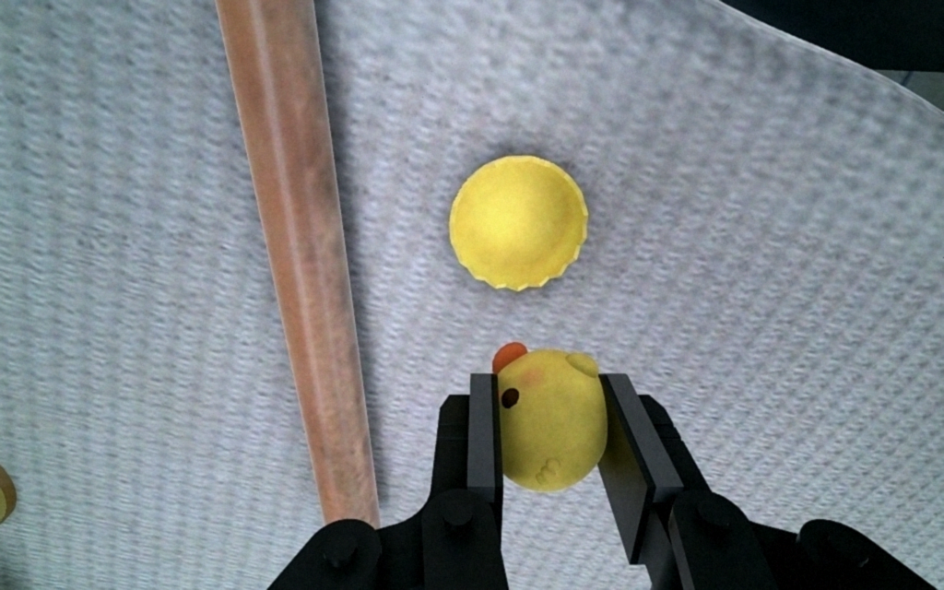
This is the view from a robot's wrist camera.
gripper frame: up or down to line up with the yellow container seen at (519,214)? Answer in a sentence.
In the end effector's frame, the vertical direction toward the yellow container seen at (519,214) is up.
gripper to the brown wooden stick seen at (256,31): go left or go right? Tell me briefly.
Looks like left.
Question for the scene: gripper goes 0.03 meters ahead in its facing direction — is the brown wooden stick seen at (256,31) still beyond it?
yes
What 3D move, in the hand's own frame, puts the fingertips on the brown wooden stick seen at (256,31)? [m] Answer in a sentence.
It's 0.076 meters left, 0.086 meters up and 0.055 meters forward.
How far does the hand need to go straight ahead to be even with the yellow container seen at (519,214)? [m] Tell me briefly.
About 0.079 meters along the axis.
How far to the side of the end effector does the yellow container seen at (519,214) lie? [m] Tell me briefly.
Just about 0.001 meters left.
